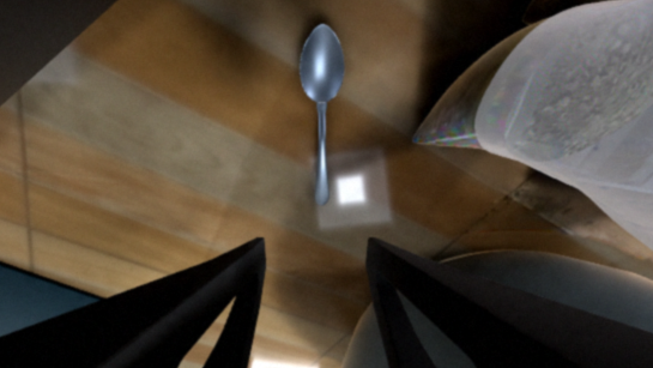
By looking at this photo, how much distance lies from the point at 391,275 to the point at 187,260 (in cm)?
25.3

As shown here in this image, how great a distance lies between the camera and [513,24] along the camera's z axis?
0.535 ft

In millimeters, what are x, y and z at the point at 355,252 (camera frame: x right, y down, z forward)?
(29, 75, 251)

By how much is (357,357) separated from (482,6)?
0.292 meters

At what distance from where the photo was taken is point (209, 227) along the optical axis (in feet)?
0.732

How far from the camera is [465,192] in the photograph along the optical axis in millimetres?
223

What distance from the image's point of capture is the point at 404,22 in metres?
0.157

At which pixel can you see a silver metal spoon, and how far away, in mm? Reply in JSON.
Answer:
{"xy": [320, 82], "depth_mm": 167}

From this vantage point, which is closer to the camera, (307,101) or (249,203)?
(307,101)

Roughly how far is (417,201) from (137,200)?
0.264m

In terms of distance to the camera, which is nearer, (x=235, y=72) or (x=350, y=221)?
(x=235, y=72)

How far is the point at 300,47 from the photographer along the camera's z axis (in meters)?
0.158

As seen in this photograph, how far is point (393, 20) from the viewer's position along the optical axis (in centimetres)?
15.6

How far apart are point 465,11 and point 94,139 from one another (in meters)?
0.287

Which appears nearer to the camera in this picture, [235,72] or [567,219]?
[235,72]

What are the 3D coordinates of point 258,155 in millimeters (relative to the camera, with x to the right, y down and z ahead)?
(-59, -23, 191)

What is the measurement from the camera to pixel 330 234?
23.7 cm

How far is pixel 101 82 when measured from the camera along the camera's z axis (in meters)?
0.157
